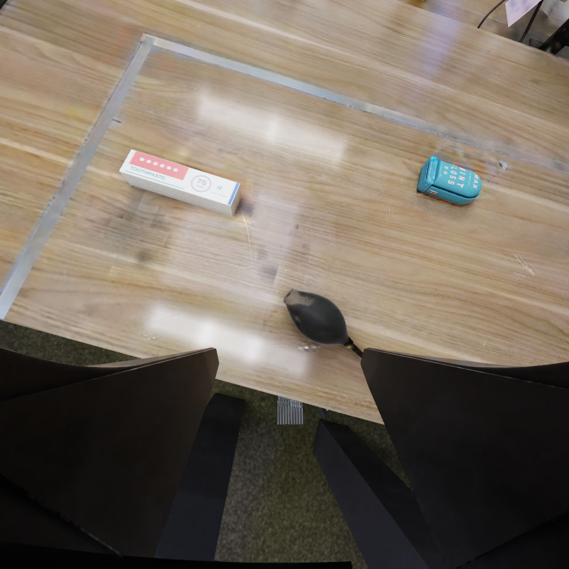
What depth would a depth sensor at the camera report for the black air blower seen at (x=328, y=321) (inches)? 10.1 inches
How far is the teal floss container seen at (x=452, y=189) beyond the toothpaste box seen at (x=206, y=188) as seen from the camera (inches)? 1.9 inches
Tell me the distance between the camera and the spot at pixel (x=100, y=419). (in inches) 1.7 inches
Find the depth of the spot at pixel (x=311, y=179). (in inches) 13.9 inches
